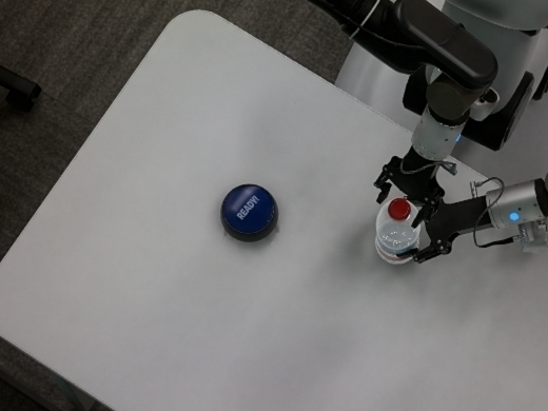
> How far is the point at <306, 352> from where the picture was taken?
The depth is 3.27 metres.
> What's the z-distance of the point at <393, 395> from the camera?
It's about 3.25 metres away.
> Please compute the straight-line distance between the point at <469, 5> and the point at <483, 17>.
About 0.03 metres.
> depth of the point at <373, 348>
Close to 3.27 metres.
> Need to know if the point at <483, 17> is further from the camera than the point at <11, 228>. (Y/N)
N
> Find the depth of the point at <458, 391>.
About 3.24 metres from the camera.
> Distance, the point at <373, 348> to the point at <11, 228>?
About 1.08 metres apart.
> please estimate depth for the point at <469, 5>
The camera is 3.09 metres from the point at <469, 5>.
